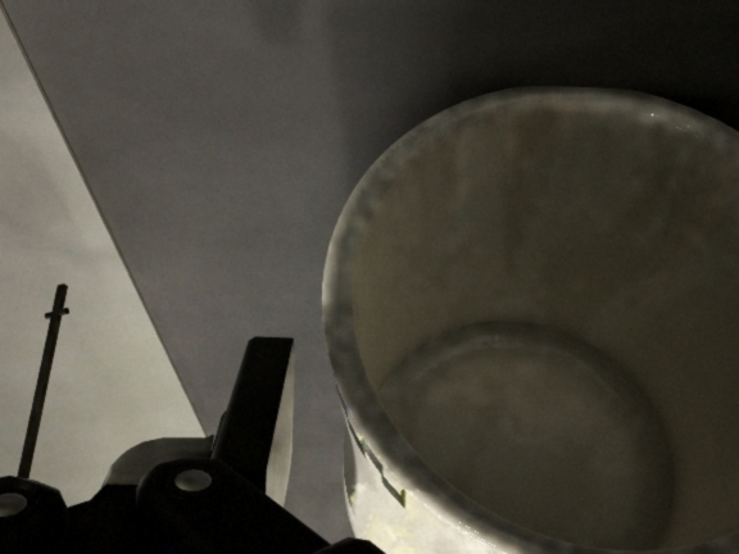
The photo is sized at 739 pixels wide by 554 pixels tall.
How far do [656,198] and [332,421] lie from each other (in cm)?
13.4

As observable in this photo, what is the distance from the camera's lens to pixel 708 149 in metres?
0.175

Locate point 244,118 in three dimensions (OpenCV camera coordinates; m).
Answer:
(-0.022, -0.028, 0.183)

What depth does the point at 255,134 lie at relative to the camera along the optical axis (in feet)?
0.611

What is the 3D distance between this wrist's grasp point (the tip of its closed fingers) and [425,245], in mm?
38

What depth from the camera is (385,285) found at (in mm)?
186

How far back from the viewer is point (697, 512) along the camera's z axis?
7.55 inches

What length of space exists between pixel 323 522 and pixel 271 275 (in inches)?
6.54

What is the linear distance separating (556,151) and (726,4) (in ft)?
0.127

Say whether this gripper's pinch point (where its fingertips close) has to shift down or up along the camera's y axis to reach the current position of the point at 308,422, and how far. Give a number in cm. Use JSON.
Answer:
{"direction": "down", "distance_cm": 2.6}

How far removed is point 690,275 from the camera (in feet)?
0.639

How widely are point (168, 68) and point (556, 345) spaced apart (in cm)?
11.1

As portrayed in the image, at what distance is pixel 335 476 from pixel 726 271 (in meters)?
0.174

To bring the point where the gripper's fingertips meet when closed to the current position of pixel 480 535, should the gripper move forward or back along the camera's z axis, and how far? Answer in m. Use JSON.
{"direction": "back", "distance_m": 0.031}

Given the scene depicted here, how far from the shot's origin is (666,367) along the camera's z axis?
8.43 inches

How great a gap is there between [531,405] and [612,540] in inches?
1.30

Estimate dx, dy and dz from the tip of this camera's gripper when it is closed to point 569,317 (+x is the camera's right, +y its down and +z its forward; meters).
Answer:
(0.013, -0.007, 0.059)

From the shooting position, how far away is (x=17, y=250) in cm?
178.0

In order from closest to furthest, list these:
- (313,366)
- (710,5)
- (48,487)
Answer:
(48,487), (710,5), (313,366)

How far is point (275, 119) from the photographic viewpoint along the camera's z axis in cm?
18.3

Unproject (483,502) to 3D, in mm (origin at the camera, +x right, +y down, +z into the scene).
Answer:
(24, 47, 217)

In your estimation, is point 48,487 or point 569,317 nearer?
point 48,487

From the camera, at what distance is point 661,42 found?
0.167m

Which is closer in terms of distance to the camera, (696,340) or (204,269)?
(696,340)

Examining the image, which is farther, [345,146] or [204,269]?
[204,269]

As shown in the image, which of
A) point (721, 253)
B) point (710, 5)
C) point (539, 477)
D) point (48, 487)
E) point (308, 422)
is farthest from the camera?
point (308, 422)

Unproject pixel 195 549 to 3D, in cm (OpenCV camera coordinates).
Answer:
(-1.7, 2.7, 10.0)
